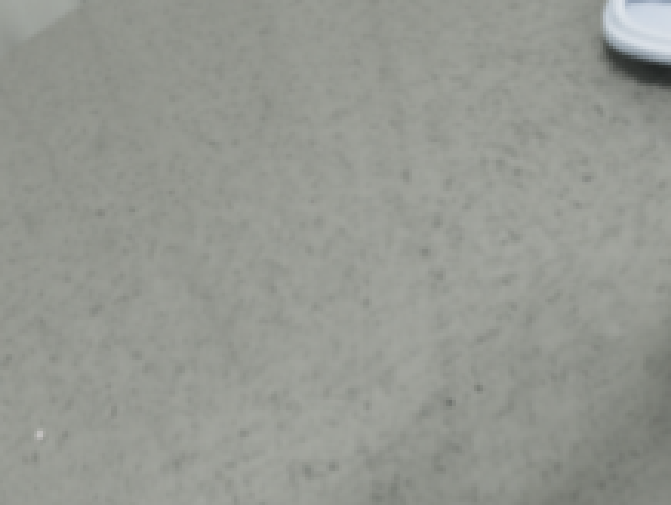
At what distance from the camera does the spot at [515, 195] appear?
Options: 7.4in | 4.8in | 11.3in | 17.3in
11.3in
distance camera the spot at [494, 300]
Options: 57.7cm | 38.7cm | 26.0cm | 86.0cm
26.0cm
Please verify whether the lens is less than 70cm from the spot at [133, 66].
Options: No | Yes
Yes
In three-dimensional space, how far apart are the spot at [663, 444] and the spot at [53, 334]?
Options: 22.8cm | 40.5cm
22.8cm
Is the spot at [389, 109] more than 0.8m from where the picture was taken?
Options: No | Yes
No
